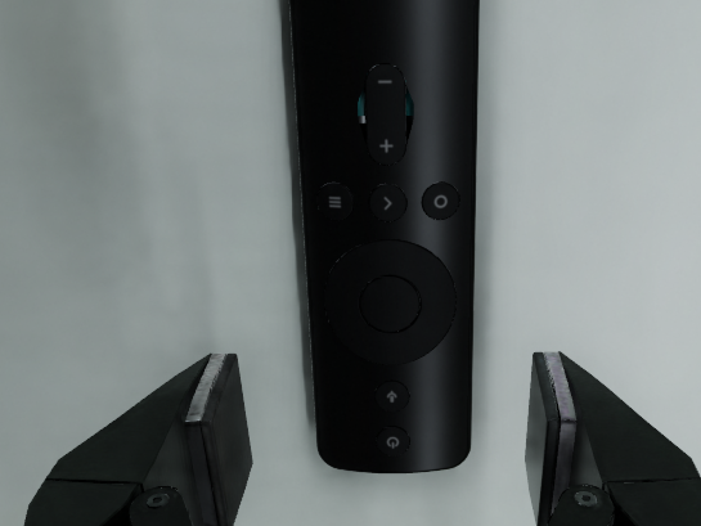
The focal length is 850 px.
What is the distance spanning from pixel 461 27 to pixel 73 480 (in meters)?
0.107

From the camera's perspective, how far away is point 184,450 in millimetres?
148

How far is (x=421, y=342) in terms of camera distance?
0.610ft

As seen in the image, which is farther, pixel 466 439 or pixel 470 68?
pixel 466 439

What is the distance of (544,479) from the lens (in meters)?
0.147

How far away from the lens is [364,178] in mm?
176

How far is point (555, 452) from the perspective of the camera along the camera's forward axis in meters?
0.145

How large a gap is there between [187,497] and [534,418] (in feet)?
0.212

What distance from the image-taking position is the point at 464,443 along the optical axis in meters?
0.196

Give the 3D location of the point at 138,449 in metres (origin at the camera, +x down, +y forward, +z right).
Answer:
(0.030, 0.136, -0.033)

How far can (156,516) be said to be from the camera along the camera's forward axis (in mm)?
122

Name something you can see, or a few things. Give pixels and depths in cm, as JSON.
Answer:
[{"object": "black remote control", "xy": [376, 81], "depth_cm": 16.9}]

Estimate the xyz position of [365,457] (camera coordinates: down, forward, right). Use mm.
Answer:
(45, 197, 4)

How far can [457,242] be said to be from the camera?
0.181 metres

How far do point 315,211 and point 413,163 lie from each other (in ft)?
0.076

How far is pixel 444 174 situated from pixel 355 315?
3.6cm
